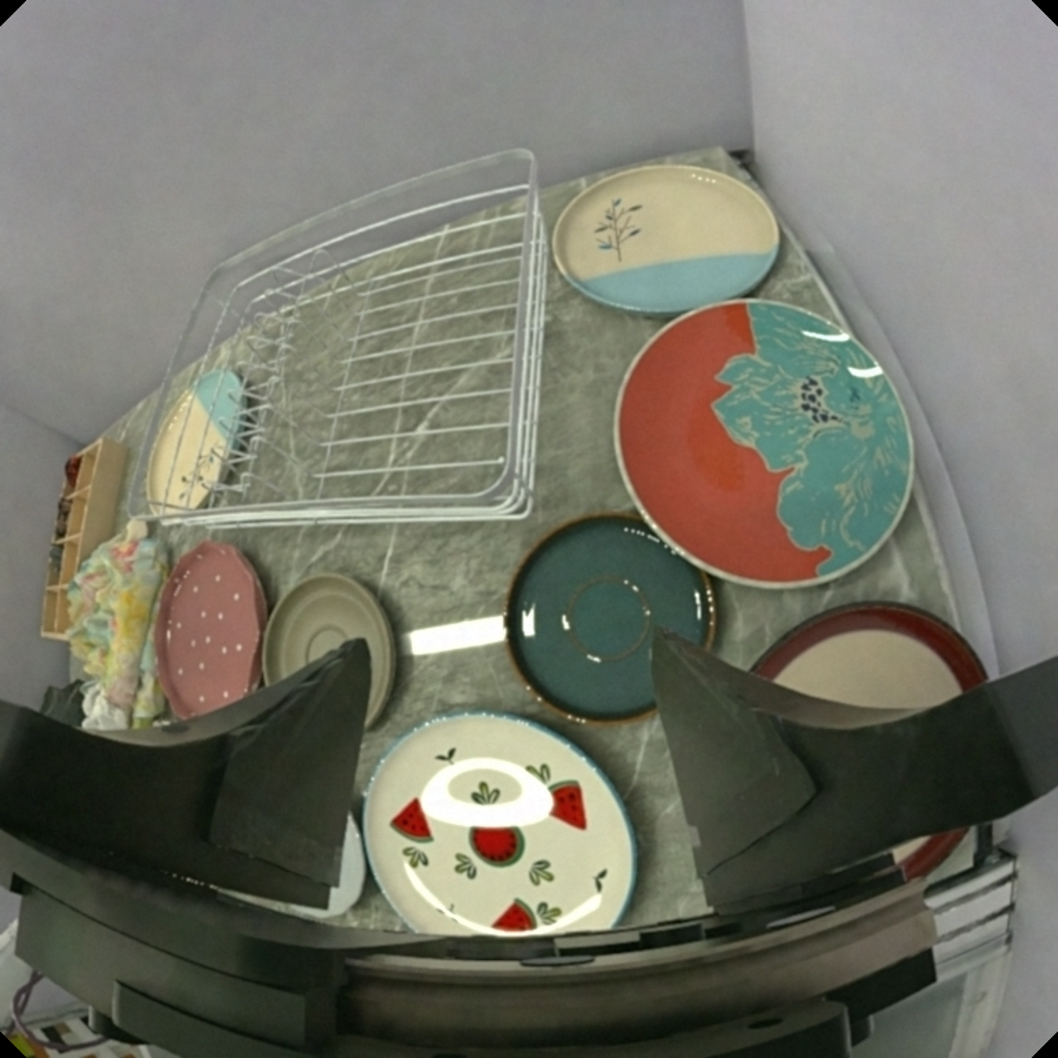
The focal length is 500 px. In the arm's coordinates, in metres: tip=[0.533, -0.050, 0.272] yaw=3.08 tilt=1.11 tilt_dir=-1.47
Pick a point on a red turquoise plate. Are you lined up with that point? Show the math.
Red turquoise plate: pixel (792, 438)
Spot straight below the gripper: (615, 645)
Gap right in the image ≈ 0.141 m
Gap up in the image ≈ 0.125 m
Image right, in the arm's axes = (cos(yaw), sin(yaw)) = (cos(3.08), sin(3.08)) = (-0.998, 0.062)
Image up, in the arm's axes = (-sin(yaw), cos(yaw)) = (-0.062, -0.998)
Move = gap right × image right + gap up × image up = 0.141 × (-0.998, 0.062) + 0.125 × (-0.062, -0.998) = (-0.148, -0.116) m
New position = tip + move = (0.533, -0.050) + (-0.148, -0.116) = (0.385, -0.166) m
Distance to move = √((-0.148)² + (-0.116)²) = 0.188 m
Lined up (within 0.02 m)? 0.188 ≥ 0.02, so no
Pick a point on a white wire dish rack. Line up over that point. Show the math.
White wire dish rack: pixel (453, 170)
Spot straight below the gripper: (615, 645)
Gap right in the image ≈ -0.075 m
Gap up in the image ≈ 0.383 m
Image right, in the arm's axes = (cos(yaw), sin(yaw)) = (cos(3.08), sin(3.08)) = (-0.998, 0.062)
Image up, in the arm's axes = (-sin(yaw), cos(yaw)) = (-0.062, -0.998)
Move = gap right × image right + gap up × image up = -0.075 × (-0.998, 0.062) + 0.383 × (-0.062, -0.998) = (0.051, -0.387) m
New position = tip + move = (0.533, -0.050) + (0.051, -0.387) = (0.584, -0.437) m
Distance to move = √(0.051² + (-0.387)²) = 0.390 m
Lined up already (within 0.02 m)? 0.390 ≥ 0.02, so no
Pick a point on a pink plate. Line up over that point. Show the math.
Pink plate: pixel (225, 593)
Spot straight below the gripper: (615, 645)
Gap right in the image ≈ -0.384 m
Gap up in the image ≈ 0.063 m
Image right, in the arm's axes = (cos(yaw), sin(yaw)) = (cos(3.08), sin(3.08)) = (-0.998, 0.062)
Image up, in the arm's axes = (-sin(yaw), cos(yaw)) = (-0.062, -0.998)
Move = gap right × image right + gap up × image up = -0.384 × (-0.998, 0.062) + 0.063 × (-0.062, -0.998) = (0.379, -0.087) m
New position = tip + move = (0.533, -0.050) + (0.379, -0.087) = (0.912, -0.137) m
Distance to move = √(0.379² + (-0.087)²) = 0.389 m
Lined up already (within 0.02 m)? 0.389 ≥ 0.02, so no
